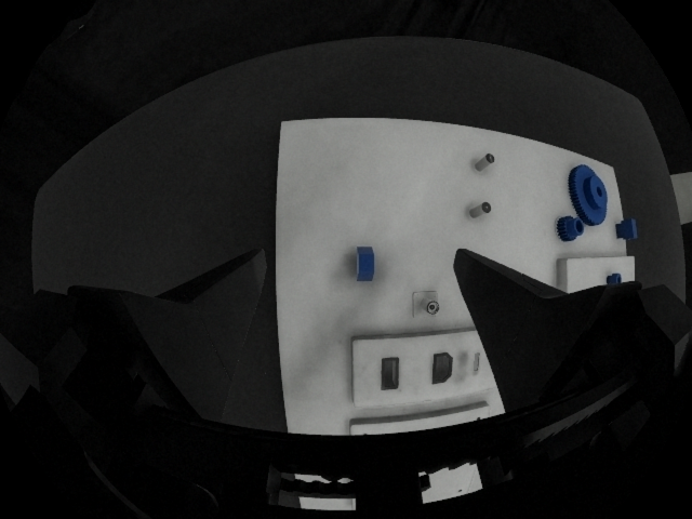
Checking: how far is the small blue gear at <568, 226> from my camera right now? Tell me briefly.
It's about 0.157 m away.

For this image, determine the depth of the blue trapezoidal peg at <362, 261>. Tell me briefly.
It's roughly 0.142 m from the lens.

The large blue gear at <595, 191> — depth? Tell me briefly.
Around 0.152 m.

